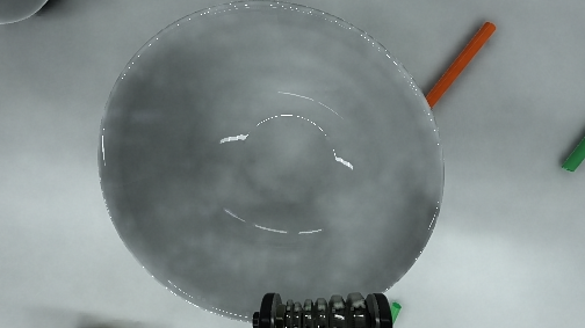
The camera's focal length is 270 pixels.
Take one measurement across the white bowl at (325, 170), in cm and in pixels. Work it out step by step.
True size ≈ 15.0 cm
Edge pixels: (102, 192), (434, 120)
Apparent size = √((434 − 102)² + (192 − 120)²) = 340 px
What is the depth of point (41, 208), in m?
0.214
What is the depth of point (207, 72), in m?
0.135
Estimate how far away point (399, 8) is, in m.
0.166
